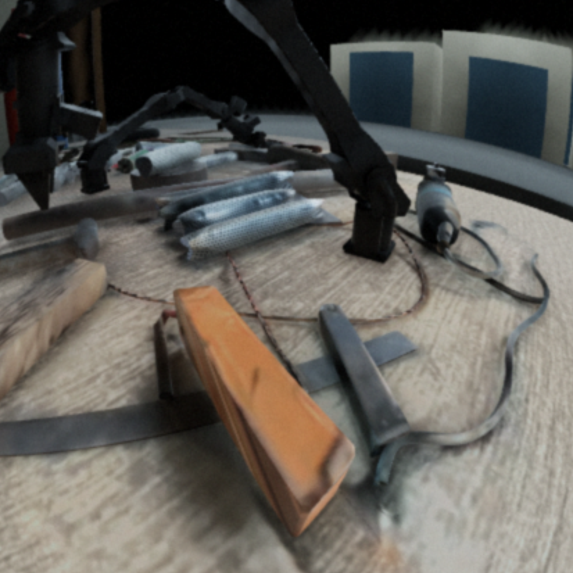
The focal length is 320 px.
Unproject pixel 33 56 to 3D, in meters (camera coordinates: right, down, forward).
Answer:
(-0.267, -0.253, 0.209)

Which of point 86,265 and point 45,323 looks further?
point 86,265

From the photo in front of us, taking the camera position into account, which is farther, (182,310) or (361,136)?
(361,136)

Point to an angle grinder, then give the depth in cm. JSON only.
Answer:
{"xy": [439, 204], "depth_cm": 44.5}

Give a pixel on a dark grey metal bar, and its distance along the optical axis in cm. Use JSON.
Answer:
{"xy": [86, 426], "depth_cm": 18.1}

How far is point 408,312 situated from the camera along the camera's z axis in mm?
323

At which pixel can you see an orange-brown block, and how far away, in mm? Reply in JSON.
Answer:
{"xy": [253, 387], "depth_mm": 168}

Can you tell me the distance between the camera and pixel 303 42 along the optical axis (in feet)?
0.914

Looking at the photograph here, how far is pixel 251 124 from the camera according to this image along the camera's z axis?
3.607ft

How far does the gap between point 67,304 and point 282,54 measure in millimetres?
347

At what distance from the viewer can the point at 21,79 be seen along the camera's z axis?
220mm

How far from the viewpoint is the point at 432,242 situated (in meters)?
0.465

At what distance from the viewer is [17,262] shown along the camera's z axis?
0.343m

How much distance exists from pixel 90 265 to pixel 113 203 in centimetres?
24.4

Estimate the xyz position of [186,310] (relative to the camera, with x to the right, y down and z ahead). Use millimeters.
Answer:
(-71, 17, 223)

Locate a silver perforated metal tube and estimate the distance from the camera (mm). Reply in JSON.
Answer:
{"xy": [146, 160], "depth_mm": 619}

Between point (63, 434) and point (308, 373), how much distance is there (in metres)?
0.189

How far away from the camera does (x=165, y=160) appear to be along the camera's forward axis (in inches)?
24.17

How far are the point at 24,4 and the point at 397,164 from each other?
1840 mm

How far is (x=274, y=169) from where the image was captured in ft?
2.607

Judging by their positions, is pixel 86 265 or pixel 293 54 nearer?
pixel 293 54
